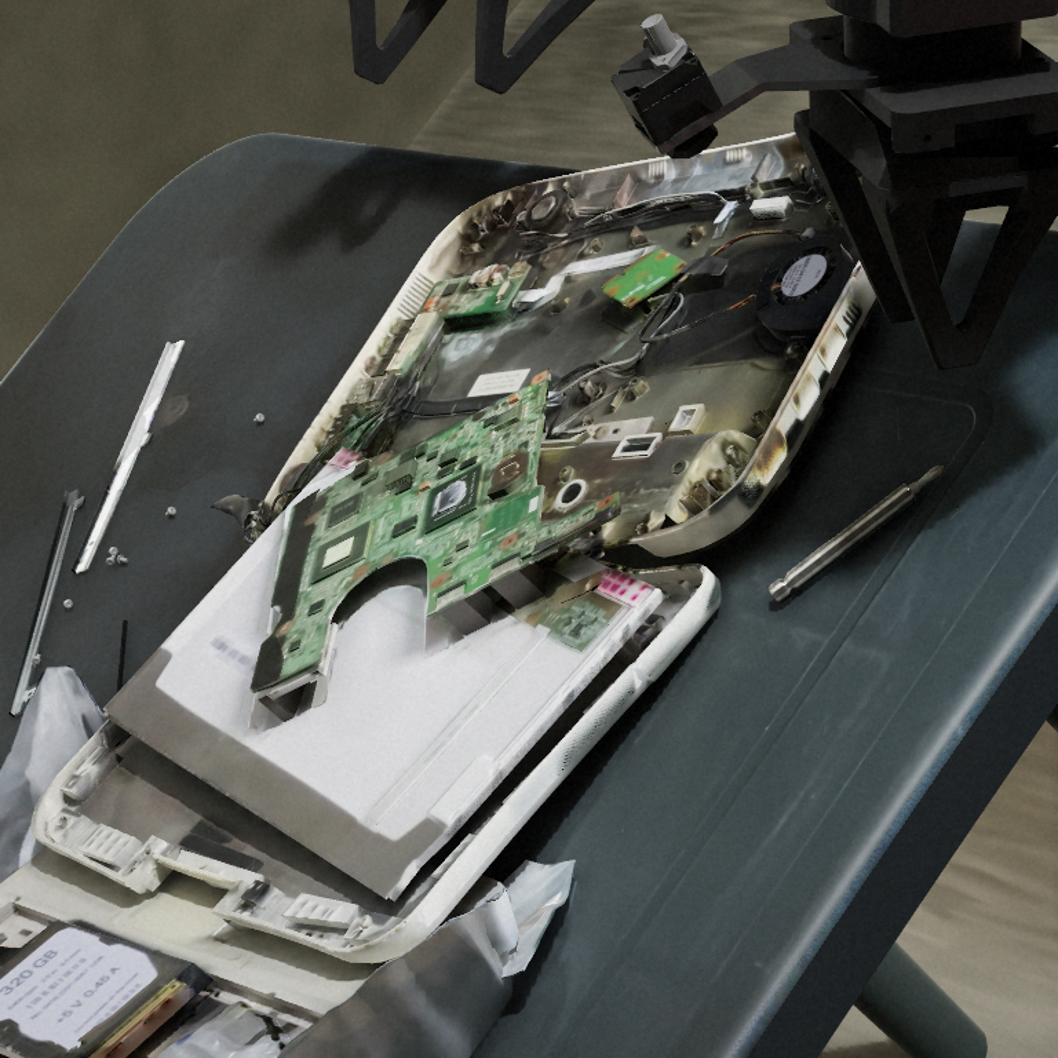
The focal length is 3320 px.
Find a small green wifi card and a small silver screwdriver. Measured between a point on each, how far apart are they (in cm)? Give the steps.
Small green wifi card: pixel (639, 277), depth ≈ 134.6 cm
Small silver screwdriver: pixel (816, 562), depth ≈ 116.3 cm
Difference in the image plane ≈ 12.7 cm
Depth difference = 134.6 − 116.3 = 18.3 cm
Total distance = √(difference in the image plane² + depth difference²) = √(12.7² + 18.3²) = 22.3 cm
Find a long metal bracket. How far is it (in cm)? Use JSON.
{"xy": [55, 551], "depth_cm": 154.0}
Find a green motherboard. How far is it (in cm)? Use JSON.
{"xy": [426, 514], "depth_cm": 128.0}
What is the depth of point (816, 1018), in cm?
106.1
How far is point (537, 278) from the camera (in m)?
1.416
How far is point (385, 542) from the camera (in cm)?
128.3
